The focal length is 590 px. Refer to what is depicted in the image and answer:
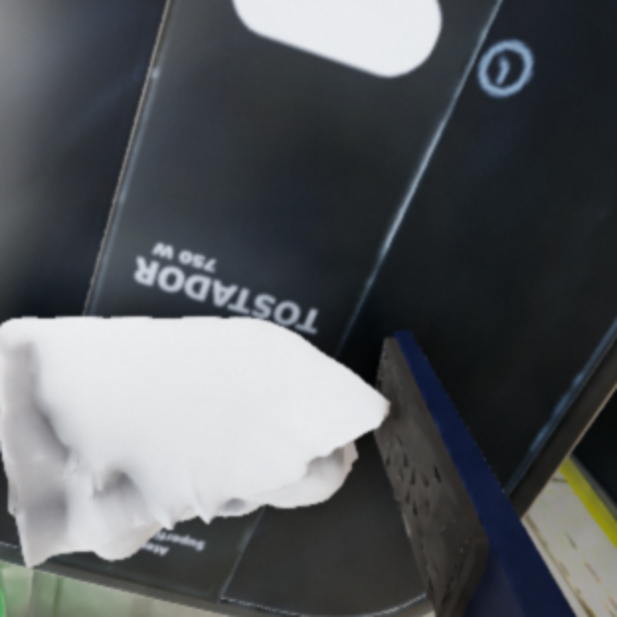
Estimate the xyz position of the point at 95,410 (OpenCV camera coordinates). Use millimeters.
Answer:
(-46, 21, 122)

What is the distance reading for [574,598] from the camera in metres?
0.832

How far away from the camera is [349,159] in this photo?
0.420 ft

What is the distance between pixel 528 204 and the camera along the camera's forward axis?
0.141 metres

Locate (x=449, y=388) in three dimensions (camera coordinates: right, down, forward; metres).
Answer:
(0.033, 0.019, 0.161)

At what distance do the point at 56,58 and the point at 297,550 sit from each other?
147 millimetres

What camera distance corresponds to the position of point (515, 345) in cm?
15.8

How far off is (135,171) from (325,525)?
11.3cm

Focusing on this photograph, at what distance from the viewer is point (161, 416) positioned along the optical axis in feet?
0.407

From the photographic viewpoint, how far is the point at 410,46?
0.395 feet

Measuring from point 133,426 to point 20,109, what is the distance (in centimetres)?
7.2

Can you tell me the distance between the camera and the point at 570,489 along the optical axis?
1.023m

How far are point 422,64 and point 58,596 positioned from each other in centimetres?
28.7

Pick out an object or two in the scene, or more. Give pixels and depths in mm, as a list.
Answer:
- white paper towel (135, 463): 129 mm

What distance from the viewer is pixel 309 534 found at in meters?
0.178
